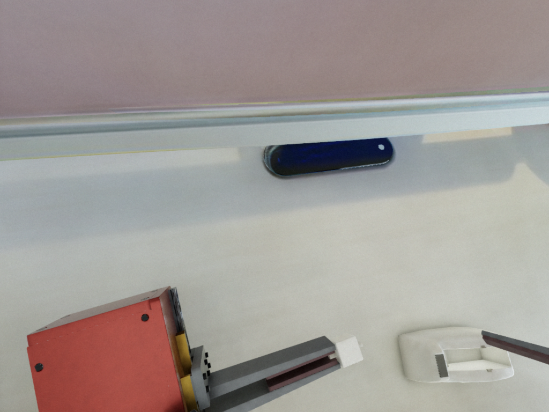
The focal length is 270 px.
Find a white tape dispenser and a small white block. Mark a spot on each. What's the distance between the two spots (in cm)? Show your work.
White tape dispenser: pixel (463, 347), depth: about 30.0 cm
Small white block: pixel (351, 348), depth: about 19.8 cm
Offset in the image plane: about 16.4 cm
Depth offset = 30.0 - 19.8 = 10.2 cm
Total distance = sqrt(offset in the image plane^2 + depth offset^2) = sqrt(16.4^2 + 10.2^2) = 19.3 cm
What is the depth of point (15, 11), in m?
0.15
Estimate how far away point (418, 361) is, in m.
0.30
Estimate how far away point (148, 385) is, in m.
0.16
